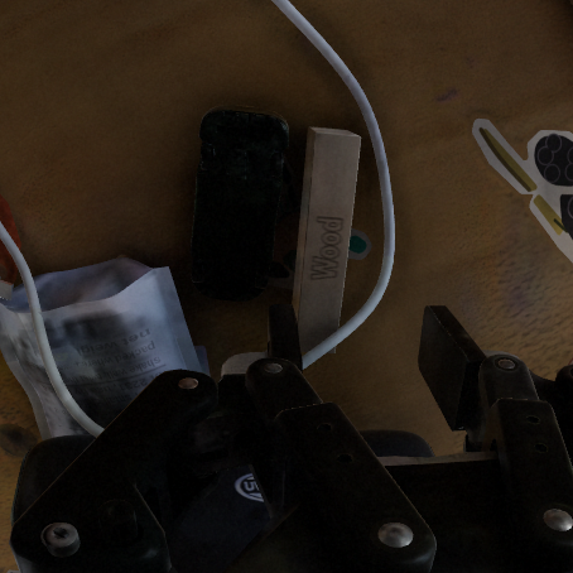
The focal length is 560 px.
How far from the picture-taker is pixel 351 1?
0.581ft

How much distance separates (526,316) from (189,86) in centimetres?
16.1

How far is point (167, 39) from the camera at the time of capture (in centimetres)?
17.8

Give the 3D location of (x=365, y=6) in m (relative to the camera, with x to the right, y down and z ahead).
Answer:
(0.028, -0.097, 0.178)

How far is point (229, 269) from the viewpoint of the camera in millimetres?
193

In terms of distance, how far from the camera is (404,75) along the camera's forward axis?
187mm

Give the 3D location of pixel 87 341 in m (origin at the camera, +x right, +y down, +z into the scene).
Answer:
(-0.068, 0.019, 0.184)

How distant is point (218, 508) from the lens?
6.36 inches

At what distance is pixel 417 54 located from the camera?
0.605 feet

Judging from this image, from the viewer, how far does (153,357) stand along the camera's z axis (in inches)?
7.69

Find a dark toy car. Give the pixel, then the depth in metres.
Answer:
[255,169], 0.175 metres

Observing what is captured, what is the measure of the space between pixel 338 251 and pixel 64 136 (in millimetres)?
106

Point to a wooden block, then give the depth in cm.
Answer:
(327,249), 18.1 cm

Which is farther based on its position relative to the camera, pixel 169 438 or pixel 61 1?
pixel 61 1

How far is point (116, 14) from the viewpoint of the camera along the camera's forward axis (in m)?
0.17

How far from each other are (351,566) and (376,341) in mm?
156

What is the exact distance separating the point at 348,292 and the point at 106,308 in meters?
0.09
